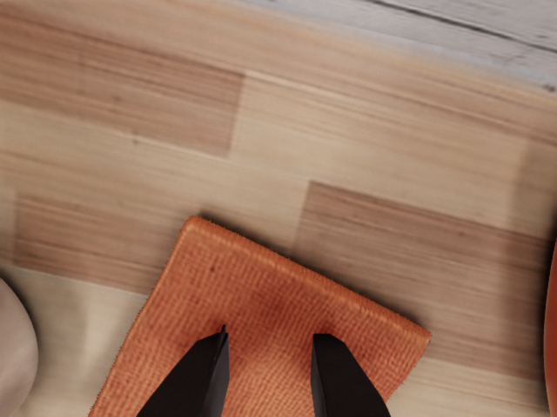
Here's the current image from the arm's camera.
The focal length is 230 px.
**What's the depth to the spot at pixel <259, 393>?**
93 millimeters.

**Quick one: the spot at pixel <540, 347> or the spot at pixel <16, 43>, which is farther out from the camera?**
The spot at pixel <540, 347>.

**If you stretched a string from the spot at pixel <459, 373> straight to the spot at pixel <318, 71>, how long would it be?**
137 millimeters.

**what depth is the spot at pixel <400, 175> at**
85 millimeters.

